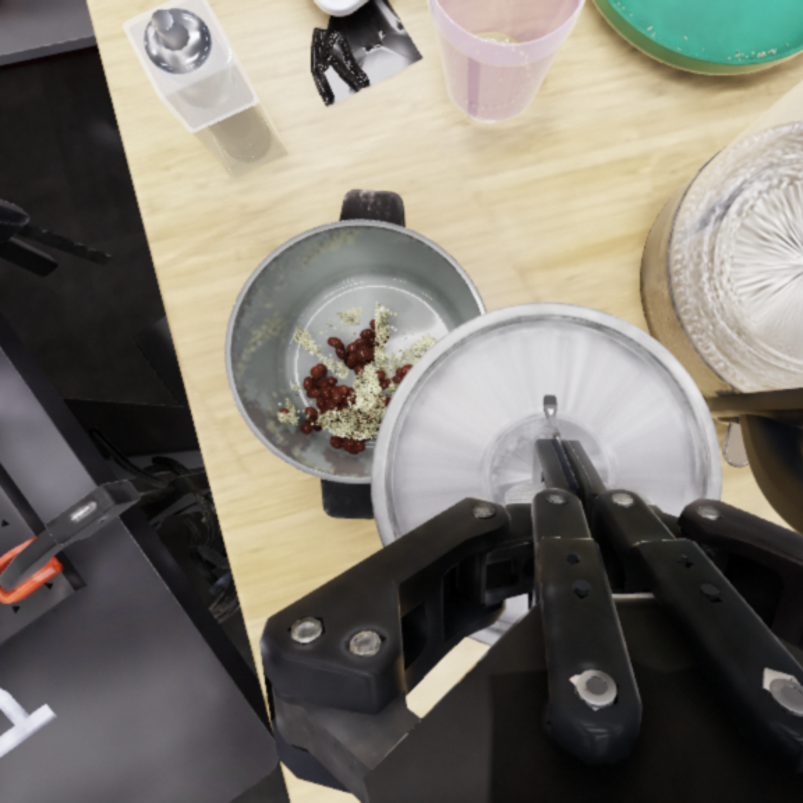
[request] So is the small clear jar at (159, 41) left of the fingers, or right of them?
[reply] Left.
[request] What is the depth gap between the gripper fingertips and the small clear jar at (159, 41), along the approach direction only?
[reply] 103mm.
